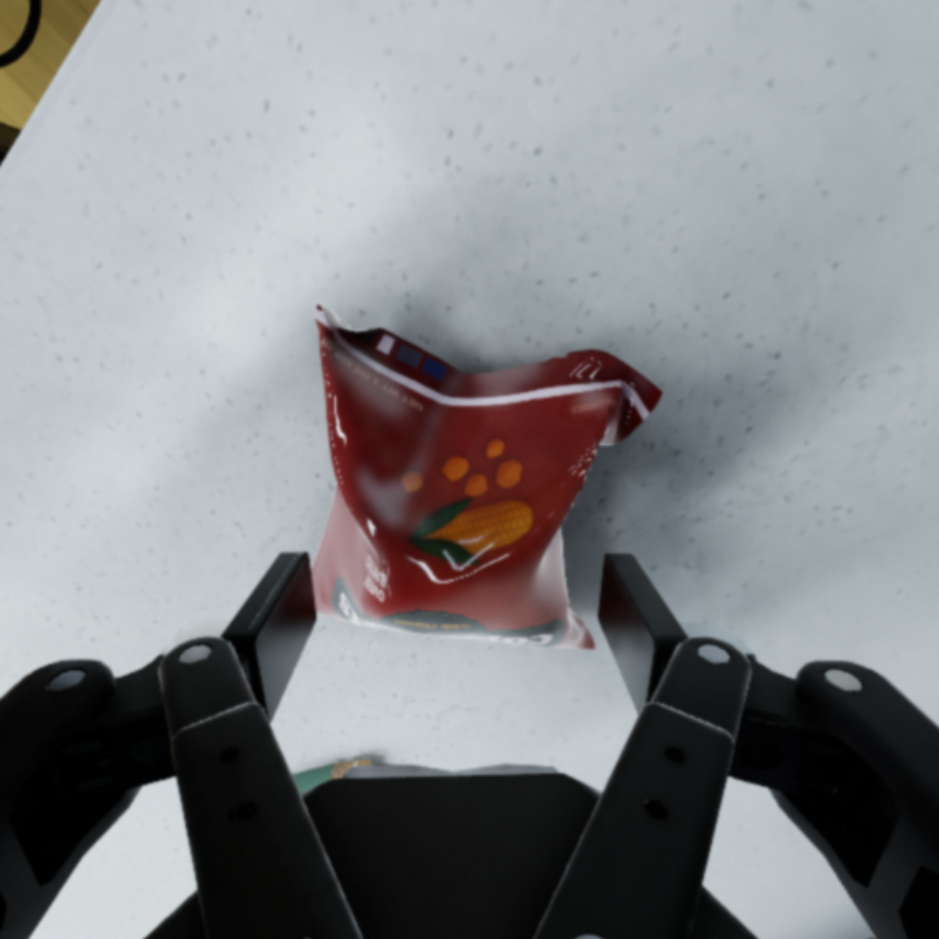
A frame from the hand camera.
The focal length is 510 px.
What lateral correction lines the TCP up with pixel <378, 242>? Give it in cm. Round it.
left: 3

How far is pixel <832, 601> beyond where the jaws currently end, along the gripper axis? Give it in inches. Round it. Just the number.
3

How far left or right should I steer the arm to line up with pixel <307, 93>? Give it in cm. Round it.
left: 5

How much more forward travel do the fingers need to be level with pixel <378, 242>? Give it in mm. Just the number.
84

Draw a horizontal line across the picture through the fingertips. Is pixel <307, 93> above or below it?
above

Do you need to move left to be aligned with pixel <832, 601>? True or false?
false

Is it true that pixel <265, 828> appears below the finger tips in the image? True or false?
true

